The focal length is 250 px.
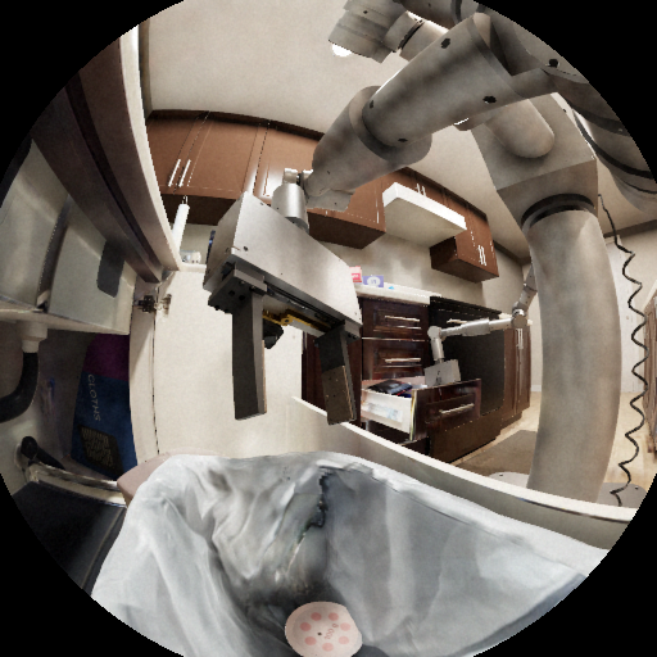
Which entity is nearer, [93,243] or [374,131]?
[374,131]

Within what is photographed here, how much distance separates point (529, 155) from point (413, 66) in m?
0.33

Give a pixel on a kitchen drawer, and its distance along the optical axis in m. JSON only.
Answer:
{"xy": [385, 408], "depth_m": 0.851}

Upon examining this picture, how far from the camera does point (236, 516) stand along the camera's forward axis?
0.596 feet

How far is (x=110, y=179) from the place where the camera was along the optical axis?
8.27 inches

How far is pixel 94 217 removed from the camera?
235 millimetres

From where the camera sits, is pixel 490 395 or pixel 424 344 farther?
pixel 490 395

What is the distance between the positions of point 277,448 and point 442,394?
0.56m

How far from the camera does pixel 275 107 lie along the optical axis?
3.718ft

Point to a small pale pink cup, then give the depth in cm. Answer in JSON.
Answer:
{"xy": [322, 608], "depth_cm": 13.4}

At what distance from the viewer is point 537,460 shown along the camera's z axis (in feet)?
0.86

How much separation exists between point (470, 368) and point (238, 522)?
131.8 centimetres

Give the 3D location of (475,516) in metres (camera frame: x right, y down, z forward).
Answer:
(0.094, 0.121, 0.106)

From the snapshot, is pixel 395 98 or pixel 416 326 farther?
pixel 416 326

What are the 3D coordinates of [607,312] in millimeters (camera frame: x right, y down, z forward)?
(391, -23, 185)

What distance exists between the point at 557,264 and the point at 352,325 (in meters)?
0.33

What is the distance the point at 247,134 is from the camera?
115.7 centimetres

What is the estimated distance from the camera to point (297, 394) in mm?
760

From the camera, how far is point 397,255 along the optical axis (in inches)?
75.43
